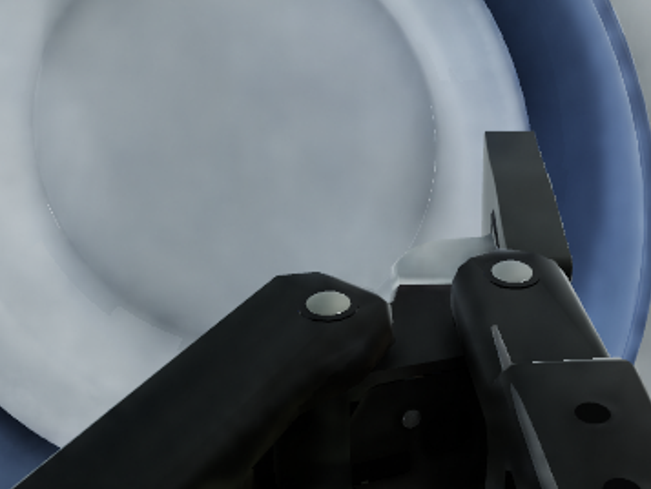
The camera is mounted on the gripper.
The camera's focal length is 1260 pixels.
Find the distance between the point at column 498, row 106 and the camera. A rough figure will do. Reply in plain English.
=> The distance from the camera to the point at column 498, row 106 is 23 centimetres.
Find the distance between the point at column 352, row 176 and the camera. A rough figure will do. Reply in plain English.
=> The distance from the camera to the point at column 352, row 176 is 27 centimetres.
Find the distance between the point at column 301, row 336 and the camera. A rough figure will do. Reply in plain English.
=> The distance from the camera to the point at column 301, row 336 is 12 centimetres.
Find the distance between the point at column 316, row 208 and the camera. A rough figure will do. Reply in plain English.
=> The distance from the camera to the point at column 316, row 208 is 27 centimetres.
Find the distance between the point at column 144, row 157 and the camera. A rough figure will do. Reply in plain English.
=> The distance from the camera to the point at column 144, row 157 is 28 centimetres.
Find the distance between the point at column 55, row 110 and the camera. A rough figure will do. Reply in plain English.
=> The distance from the camera to the point at column 55, row 110 is 28 centimetres.
